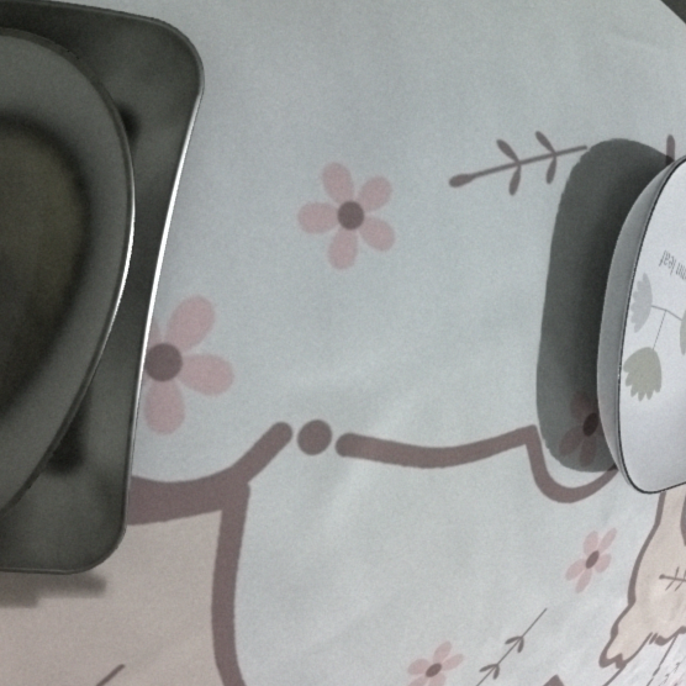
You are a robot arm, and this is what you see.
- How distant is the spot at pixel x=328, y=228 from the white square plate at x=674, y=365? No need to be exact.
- 24 centimeters.
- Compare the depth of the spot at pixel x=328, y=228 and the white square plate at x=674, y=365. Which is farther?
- The white square plate at x=674, y=365.
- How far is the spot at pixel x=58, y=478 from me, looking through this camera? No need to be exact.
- 14 centimeters.
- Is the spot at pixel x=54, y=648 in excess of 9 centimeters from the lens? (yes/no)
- Yes.
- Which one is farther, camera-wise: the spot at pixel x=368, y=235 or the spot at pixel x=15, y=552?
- The spot at pixel x=368, y=235.
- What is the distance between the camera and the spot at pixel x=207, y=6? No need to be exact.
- 15 centimeters.
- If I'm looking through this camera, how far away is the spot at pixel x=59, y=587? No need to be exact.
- 16 centimeters.
